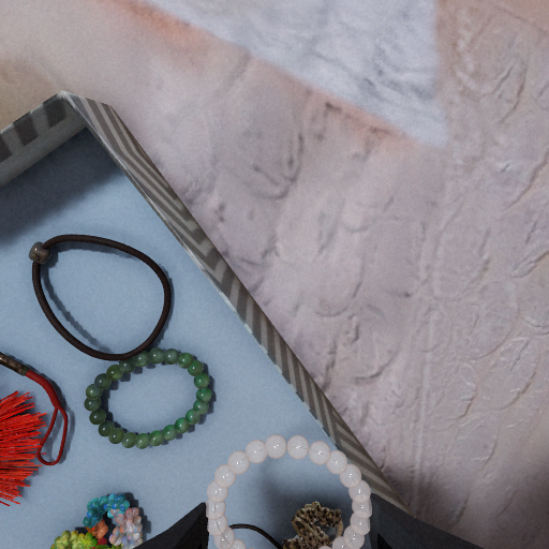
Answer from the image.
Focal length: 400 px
**Question:** How far is the red knot tassel charm near (11,365) from me, looking through this camera?
**Answer:** 198 mm

**Question:** Compute the depth of the white bead bracelet near (219,529) in camera coordinates.
**Answer:** 151 mm

**Question:** the depth at the green bead bracelet near (90,403)?
**Answer:** 204 mm

**Question:** Depth estimate for the colourful flower bead bracelet near (97,528), please.
**Answer:** 231 mm

